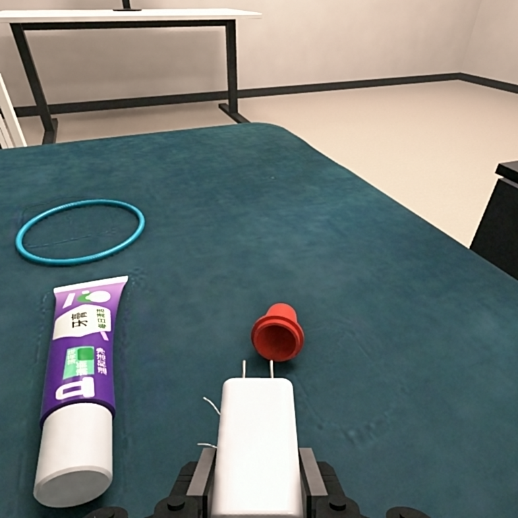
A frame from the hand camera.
the small red cup L-R distance from jaws (inches)	right: 0.5
the small red cup depth along approach from the jaw tips (inches)	4.2
wrist-cam end effector alignment to the light blue ring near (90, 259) (inches)	left: 5.8 and up: 3.9
distance camera to the light blue ring (inches)	12.7
